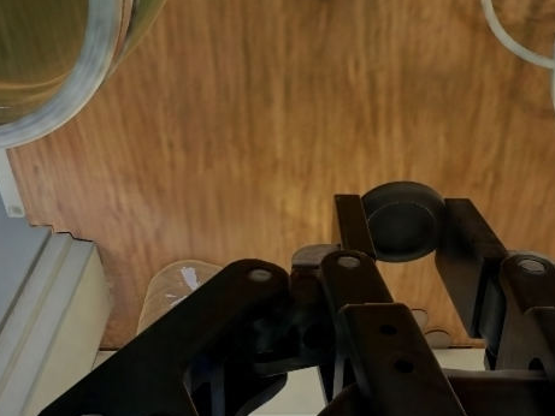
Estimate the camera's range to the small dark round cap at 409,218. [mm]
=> Roughly 167 mm.
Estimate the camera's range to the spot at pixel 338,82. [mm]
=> Roughly 310 mm.
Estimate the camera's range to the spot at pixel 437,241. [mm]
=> Roughly 170 mm.
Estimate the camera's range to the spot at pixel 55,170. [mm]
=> Roughly 343 mm.
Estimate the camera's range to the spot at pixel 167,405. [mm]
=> Roughly 86 mm.
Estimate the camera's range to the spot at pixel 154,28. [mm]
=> Roughly 295 mm.
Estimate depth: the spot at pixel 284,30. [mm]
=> Roughly 295 mm.
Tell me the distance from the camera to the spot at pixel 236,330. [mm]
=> Roughly 108 mm.
